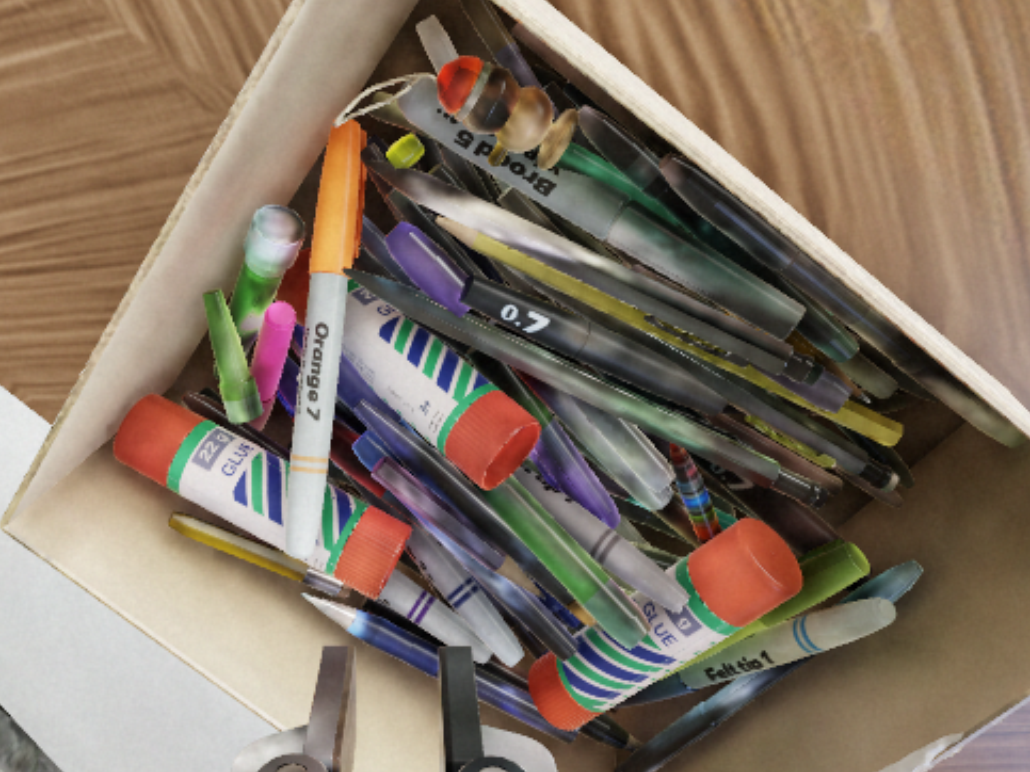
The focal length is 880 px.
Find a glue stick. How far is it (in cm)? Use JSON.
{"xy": [180, 446], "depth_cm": 28.7}
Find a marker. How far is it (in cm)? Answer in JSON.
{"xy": [316, 468], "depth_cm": 26.5}
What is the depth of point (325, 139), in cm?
29.4
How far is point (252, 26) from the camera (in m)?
0.294
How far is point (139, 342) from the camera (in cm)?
25.6
